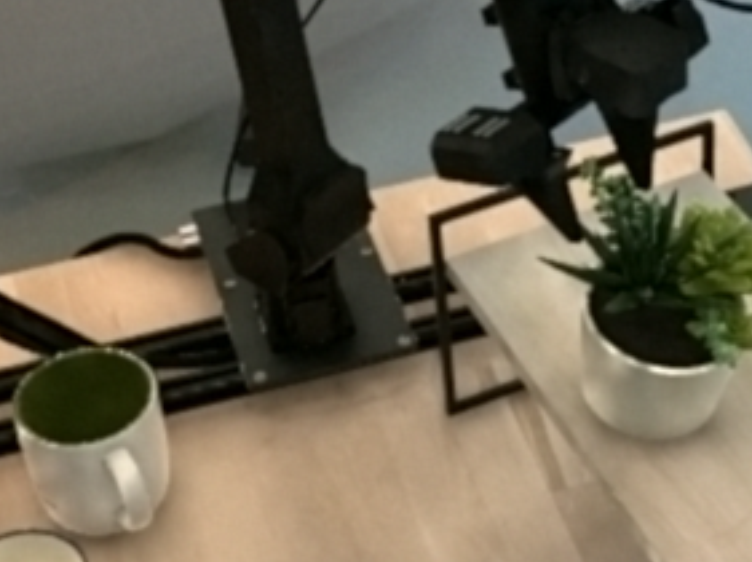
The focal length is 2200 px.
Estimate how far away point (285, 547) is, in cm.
150.3
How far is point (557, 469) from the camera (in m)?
1.545
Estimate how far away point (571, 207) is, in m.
1.272
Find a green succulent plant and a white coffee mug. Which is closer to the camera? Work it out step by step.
Green succulent plant: pixel (632, 359), depth ~ 129.2 cm
White coffee mug: pixel (108, 458), depth ~ 145.1 cm
Depths: 129.2 < 145.1
Closer to the camera: green succulent plant
